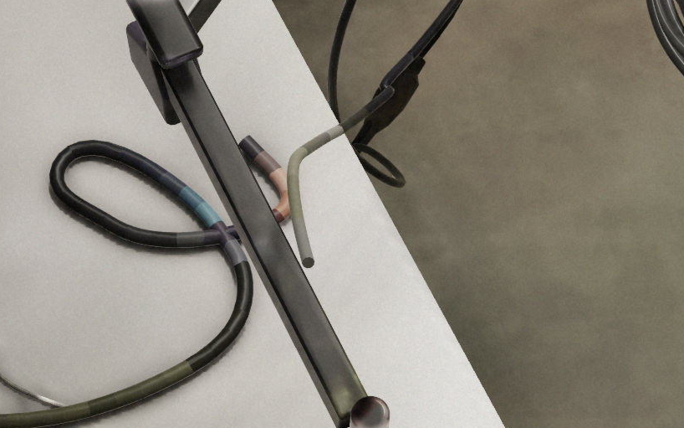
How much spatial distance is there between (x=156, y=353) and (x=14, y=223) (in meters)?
0.122

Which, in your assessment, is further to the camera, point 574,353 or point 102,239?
point 574,353

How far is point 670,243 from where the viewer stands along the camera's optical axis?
2607mm

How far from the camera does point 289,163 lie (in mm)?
1214

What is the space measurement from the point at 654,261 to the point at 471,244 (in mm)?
175

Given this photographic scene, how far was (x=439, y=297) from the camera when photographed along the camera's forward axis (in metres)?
2.587

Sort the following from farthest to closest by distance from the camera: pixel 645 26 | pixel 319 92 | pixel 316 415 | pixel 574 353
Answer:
pixel 645 26, pixel 574 353, pixel 319 92, pixel 316 415

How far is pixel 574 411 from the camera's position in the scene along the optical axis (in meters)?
2.524

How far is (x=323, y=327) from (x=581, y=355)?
1.360 m

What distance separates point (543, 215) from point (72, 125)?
106.7cm

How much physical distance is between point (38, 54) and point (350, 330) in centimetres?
26.7

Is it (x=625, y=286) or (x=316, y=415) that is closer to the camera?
(x=316, y=415)

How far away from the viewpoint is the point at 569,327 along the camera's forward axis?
8.421 ft

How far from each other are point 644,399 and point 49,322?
1.074m

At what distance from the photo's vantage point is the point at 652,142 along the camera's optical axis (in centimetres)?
266.2

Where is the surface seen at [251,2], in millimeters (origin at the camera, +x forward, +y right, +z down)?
(1659, -55, -129)

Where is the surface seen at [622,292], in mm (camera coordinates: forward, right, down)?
(2583, 265, 74)

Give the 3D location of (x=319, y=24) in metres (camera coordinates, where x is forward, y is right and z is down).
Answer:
(2.742, -0.023, -0.190)

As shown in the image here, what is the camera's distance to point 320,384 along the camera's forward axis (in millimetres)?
1205

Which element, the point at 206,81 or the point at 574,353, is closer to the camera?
the point at 206,81

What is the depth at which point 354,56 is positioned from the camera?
107.16 inches

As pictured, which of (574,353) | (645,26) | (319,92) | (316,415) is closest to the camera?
(316,415)

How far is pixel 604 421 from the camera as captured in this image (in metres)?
2.518
